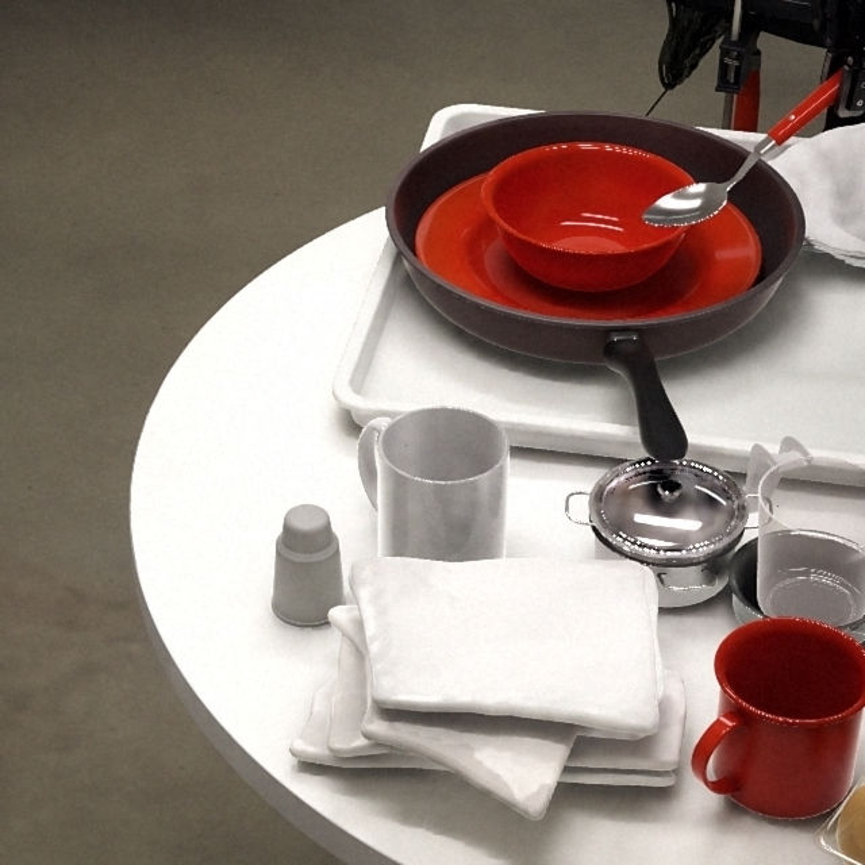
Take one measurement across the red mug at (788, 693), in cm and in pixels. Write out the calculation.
Physical span ≈ 11.4 cm
Endpoints: (761, 814), (806, 619)
Span in the image = √((806 − 761)² + (814 − 619)²) = 200 px
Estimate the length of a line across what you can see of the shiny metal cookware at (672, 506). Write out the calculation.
Physical span ≈ 9.5 cm
Endpoints: (593, 506), (745, 506)
Span in the image = 745 − 593 = 152 px
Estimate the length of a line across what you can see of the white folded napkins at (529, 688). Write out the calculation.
Physical span ≈ 21.2 cm
Endpoints: (324, 682), (685, 693)
Span in the image = √((685 − 324)² + (693 − 682)²) = 361 px
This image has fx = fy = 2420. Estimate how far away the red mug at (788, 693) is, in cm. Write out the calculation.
Distance from the camera = focal length × physical span / span in the image = 2420 × 11.4 / 200 = 137.9 cm
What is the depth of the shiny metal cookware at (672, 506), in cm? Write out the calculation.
Distance from the camera = focal length × physical span / span in the image = 2420 × 9.5 / 152 = 151.2 cm
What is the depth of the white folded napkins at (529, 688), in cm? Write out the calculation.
Distance from the camera = focal length × physical span / span in the image = 2420 × 21.2 / 361 = 142.1 cm
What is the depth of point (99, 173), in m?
3.387
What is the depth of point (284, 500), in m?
1.607
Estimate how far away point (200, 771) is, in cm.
242.1
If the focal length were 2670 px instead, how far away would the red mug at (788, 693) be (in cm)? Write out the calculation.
Distance from the camera = focal length × physical span / span in the image = 2670 × 11.4 / 200 = 152.2 cm
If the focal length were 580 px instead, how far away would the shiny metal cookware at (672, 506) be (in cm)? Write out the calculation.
Distance from the camera = focal length × physical span / span in the image = 580 × 9.5 / 152 = 36.2 cm
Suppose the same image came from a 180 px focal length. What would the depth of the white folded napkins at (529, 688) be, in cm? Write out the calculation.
Distance from the camera = focal length × physical span / span in the image = 180 × 21.2 / 361 = 10.6 cm
